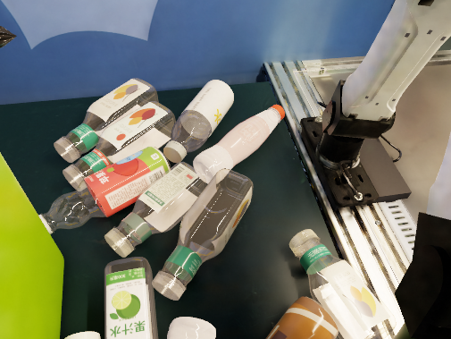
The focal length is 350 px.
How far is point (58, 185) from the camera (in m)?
0.561
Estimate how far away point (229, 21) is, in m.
0.706
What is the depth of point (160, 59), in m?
0.740
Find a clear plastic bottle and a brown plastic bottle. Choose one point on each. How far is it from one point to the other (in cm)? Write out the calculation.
Clear plastic bottle: at (145, 222), depth: about 47.2 cm
Brown plastic bottle: at (302, 328), depth: about 38.6 cm
Gap in the image plane: about 22.7 cm
Depth gap = 47.2 - 38.6 = 8.6 cm
Total distance = sqrt(gap in the image plane^2 + depth gap^2) = sqrt(22.7^2 + 8.6^2) = 24.3 cm
